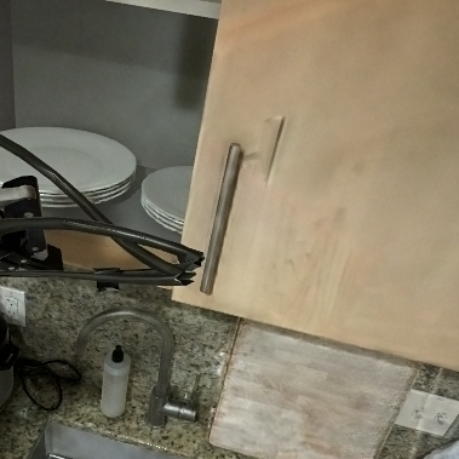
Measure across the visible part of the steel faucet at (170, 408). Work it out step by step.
Real size ≈ 8.4 cm
Endpoints: (149, 405), (183, 411)
Apparent size = √((183 - 149)² + (411 - 405)²) = 35 px
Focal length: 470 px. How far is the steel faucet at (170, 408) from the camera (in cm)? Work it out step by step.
Distance from the camera = focal length × real size / apparent size = 470 × 8.4 / 35 = 112.8 cm
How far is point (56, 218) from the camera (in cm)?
19.3
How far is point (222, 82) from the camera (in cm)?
50.5
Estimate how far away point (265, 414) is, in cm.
107.1
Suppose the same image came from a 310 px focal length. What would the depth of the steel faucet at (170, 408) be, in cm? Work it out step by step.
Distance from the camera = focal length × real size / apparent size = 310 × 8.4 / 35 = 74.4 cm
